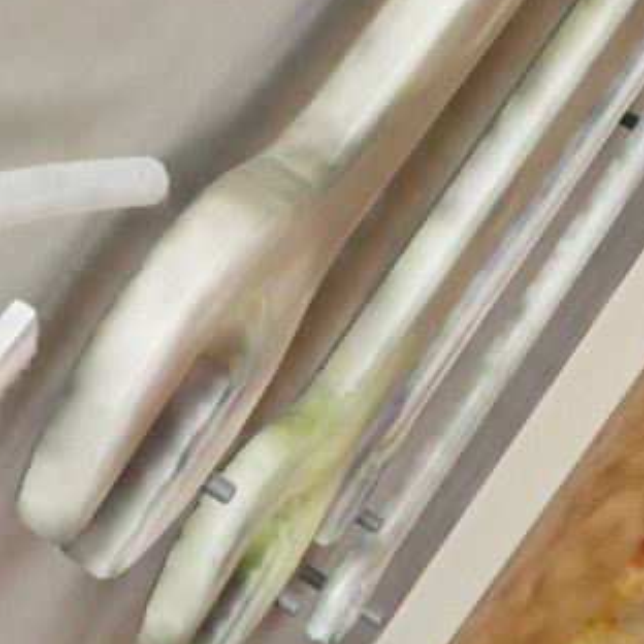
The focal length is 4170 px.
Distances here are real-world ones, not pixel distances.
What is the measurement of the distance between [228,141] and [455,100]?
71 mm

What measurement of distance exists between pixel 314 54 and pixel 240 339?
0.03 m

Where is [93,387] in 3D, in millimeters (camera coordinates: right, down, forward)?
(-17, 5, 316)

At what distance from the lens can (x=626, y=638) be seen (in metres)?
0.52

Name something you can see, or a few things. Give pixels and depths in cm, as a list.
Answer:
- largest wrench (261,240): 32.2 cm
- small wrench (583,232): 47.6 cm

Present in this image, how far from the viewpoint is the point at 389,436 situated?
43.7cm

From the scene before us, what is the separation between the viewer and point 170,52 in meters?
0.31

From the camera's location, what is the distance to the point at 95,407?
1.038 feet

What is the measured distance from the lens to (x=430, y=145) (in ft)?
1.34

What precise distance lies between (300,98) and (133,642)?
81 millimetres

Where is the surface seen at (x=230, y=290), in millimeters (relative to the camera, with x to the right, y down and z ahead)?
(-7, -2, 322)

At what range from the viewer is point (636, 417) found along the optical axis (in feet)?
1.82

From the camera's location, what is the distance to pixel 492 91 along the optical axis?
0.42 meters

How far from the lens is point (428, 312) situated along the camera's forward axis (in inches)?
15.67
